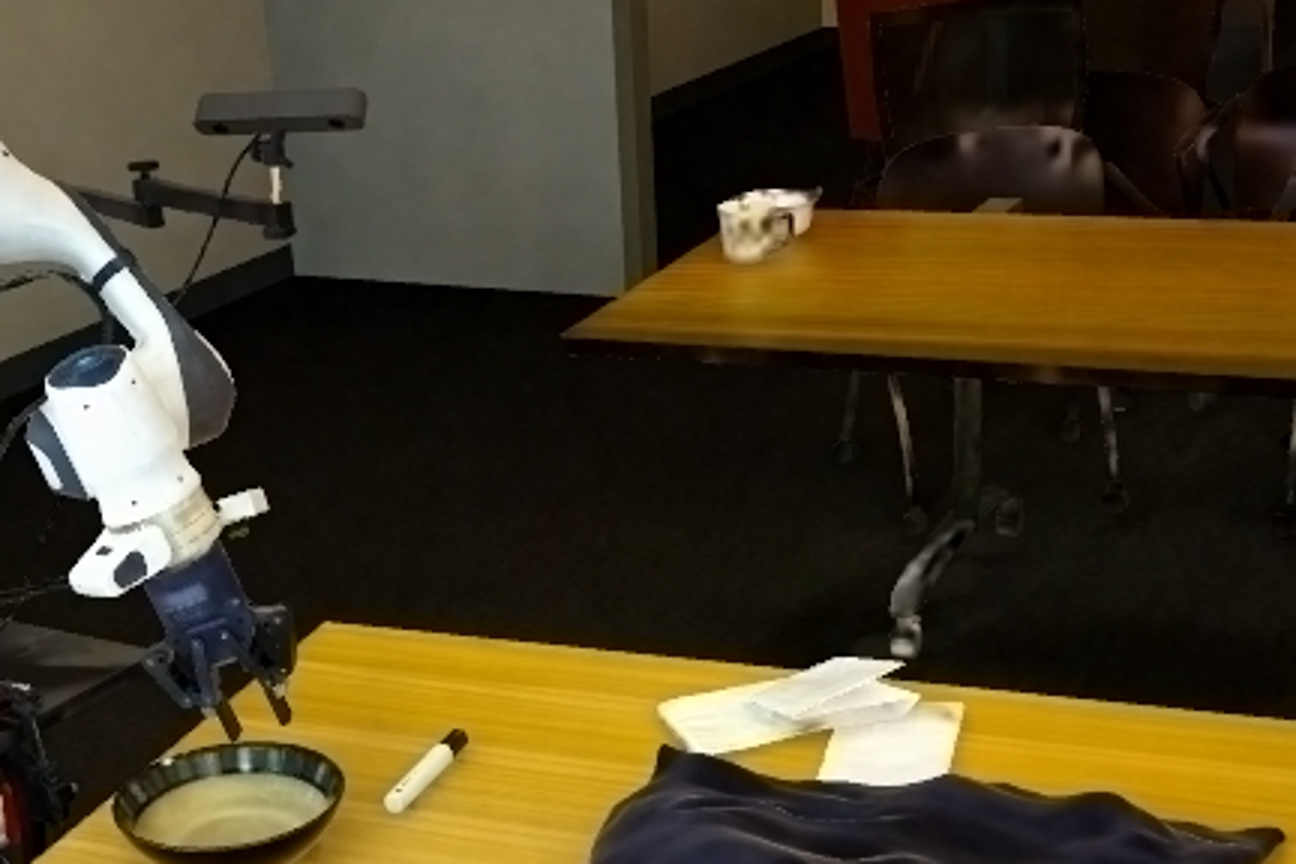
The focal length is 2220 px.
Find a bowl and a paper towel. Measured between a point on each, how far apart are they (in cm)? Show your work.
Bowl: pixel (172, 808), depth ≈ 197.1 cm
Paper towel: pixel (808, 700), depth ≈ 204.3 cm
Offset in the image plane ≈ 58.5 cm
Depth offset = 204.3 − 197.1 = 7.2 cm
Straight-line distance = √(offset in the image plane² + depth offset²) = √(58.5² + 7.2²) = 58.9 cm
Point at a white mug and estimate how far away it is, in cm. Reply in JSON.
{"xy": [739, 244], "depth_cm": 362.3}
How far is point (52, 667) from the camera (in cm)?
238.3
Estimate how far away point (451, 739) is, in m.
2.070
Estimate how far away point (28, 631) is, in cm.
249.2
